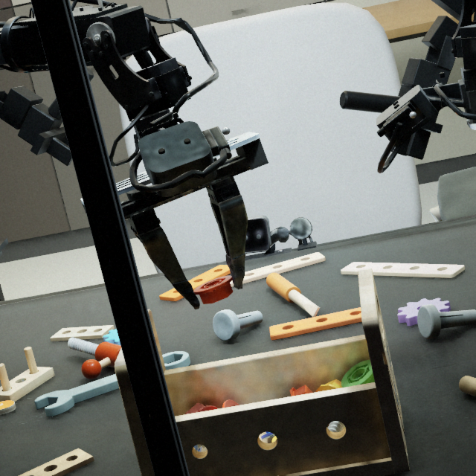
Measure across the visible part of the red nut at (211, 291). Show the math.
Real size ≈ 2.7 cm
Edges: (200, 296), (230, 284)
Size in the image = √((230 - 200)² + (296 - 284)²) = 32 px
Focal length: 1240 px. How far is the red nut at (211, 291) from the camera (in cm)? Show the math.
Depth = focal length · real size / size in the image = 1240 · 2.7 / 32 = 104.6 cm
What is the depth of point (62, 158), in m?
1.686
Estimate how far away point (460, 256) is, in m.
1.427
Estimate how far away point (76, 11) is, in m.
1.007
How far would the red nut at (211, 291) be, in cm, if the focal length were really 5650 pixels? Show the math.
Depth = focal length · real size / size in the image = 5650 · 2.7 / 32 = 476.7 cm
